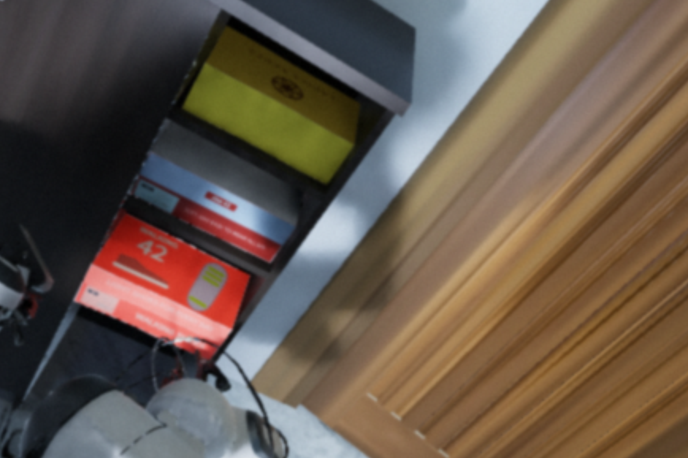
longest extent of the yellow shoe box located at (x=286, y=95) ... 0.28m
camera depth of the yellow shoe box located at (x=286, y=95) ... 1.22m
